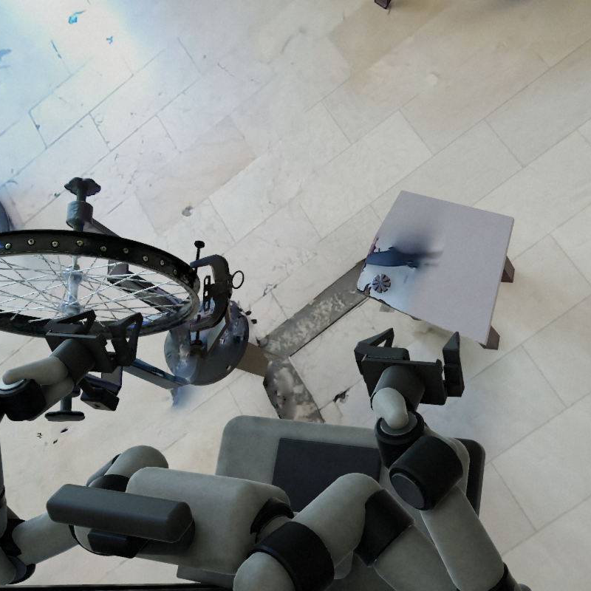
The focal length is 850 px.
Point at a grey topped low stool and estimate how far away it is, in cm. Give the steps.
Pixel: (464, 245)
Edges: (368, 251), (500, 283)
Size in pixels = √((500 − 368)² + (283 − 251)²) = 136 px
Actual size ≈ 24.9 cm
Distance = focal length × actual size / size in pixels = 850 × 24.9 / 136 = 155.6 cm
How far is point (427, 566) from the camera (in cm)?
107.0
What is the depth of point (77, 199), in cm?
148.0
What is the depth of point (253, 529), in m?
1.043
